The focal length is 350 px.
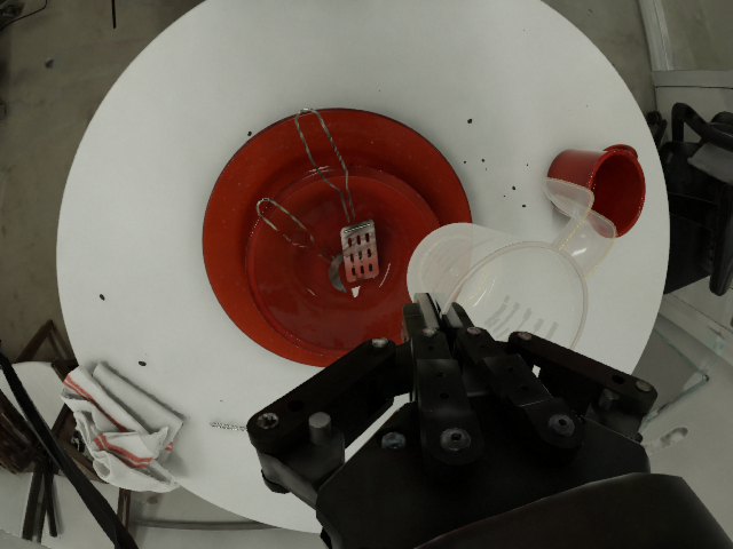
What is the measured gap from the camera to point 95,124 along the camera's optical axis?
268 millimetres

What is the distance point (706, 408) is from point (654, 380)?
0.250 meters

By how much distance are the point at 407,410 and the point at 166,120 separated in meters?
0.339

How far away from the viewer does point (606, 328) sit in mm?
445

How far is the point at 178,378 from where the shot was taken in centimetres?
39.0

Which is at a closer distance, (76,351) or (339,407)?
(339,407)

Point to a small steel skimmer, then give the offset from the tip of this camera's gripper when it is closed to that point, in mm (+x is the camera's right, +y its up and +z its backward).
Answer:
[335, 279], offset (-60, 13, -173)

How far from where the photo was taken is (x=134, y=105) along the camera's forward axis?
27.0 cm

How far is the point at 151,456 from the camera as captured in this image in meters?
0.354

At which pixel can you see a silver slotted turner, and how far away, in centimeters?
(368, 229), 29.6 centimeters

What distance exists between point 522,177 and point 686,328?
1564mm

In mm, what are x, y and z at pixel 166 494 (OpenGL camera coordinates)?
(-703, -775, -923)

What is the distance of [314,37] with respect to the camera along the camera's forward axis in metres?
0.272

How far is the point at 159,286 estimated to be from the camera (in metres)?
0.343

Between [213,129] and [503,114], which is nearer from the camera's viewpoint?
[213,129]

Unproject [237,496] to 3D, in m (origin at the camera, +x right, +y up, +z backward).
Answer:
(-0.222, -0.384, -0.492)

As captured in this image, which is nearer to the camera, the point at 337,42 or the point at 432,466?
the point at 432,466

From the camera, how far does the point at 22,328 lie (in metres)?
1.060

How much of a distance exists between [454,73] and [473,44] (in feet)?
0.136

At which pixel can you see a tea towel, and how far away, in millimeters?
[110,446], 319 millimeters
